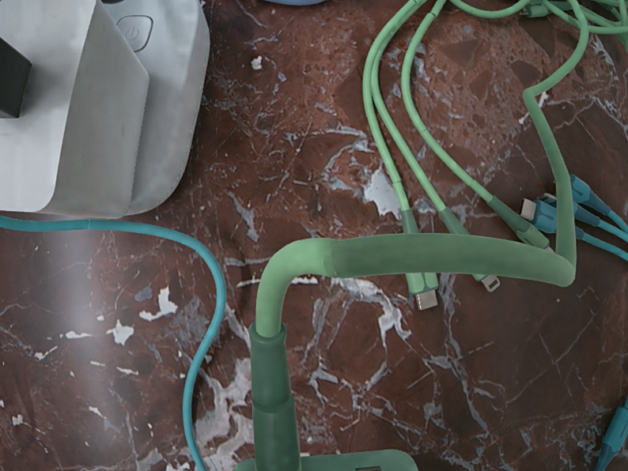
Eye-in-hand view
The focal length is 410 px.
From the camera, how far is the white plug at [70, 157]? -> roughly 7.9 cm
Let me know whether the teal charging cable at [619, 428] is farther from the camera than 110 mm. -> yes
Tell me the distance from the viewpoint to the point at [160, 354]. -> roughly 15.7 cm
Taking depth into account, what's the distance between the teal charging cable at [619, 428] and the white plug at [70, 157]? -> roughly 26.6 cm
